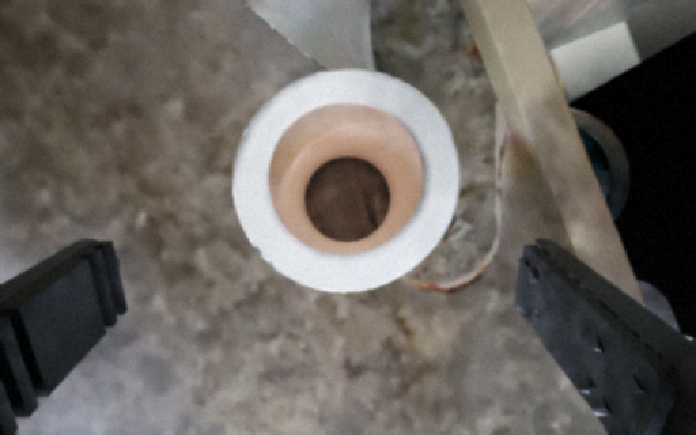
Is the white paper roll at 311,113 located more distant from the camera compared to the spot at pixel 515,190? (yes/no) no
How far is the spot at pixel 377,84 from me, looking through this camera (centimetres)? 12.3
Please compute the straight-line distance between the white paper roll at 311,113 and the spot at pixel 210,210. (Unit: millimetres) 119
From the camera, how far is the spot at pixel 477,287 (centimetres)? 22.0
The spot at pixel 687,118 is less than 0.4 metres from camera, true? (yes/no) no
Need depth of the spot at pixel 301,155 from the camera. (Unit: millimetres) 166
